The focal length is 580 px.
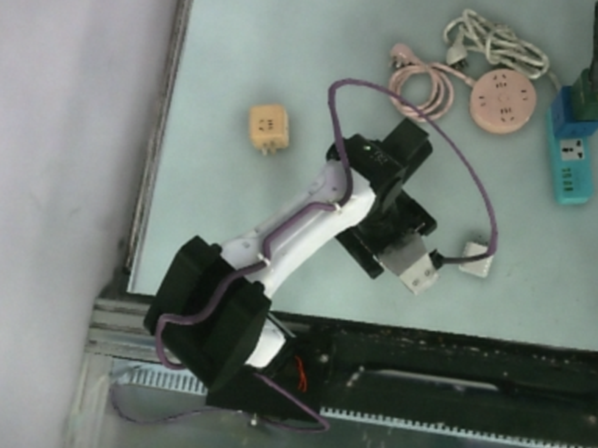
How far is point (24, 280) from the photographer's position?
2.592ft

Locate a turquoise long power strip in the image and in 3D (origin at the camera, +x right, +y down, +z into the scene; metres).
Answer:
[573, 177], at (0.422, -0.072, 0.879)

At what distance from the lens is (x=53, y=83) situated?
2.657 ft

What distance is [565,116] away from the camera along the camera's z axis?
0.842 meters

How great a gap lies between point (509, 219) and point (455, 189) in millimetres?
97

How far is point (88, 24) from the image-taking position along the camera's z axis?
2.876ft

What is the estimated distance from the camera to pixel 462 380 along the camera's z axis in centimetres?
86.2

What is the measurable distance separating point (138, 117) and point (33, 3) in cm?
32.7

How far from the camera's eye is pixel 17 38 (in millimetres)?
730

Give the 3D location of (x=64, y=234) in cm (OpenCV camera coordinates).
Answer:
(-35.0, 1.7, 87.3)

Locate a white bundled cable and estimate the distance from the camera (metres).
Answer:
[456, 50], 0.950 metres

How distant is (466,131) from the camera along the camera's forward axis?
3.124 feet

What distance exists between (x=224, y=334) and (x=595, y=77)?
0.519m

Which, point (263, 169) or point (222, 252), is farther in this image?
point (263, 169)

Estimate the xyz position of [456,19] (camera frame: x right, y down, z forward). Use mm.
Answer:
(266, -344, 973)

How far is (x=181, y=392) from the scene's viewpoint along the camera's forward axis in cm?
92.4

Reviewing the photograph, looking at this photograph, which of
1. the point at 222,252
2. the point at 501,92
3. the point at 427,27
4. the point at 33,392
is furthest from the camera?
the point at 427,27

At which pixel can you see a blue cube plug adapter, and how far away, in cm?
(562, 117), 84.9 cm

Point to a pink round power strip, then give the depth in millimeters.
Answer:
(497, 97), 926 millimeters

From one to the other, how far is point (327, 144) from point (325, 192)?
42.3cm

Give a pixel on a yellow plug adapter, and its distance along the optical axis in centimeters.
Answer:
(264, 119), 94.7 centimeters

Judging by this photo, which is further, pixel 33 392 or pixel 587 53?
pixel 587 53

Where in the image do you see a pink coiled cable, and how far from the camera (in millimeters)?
(403, 55), 961 millimeters
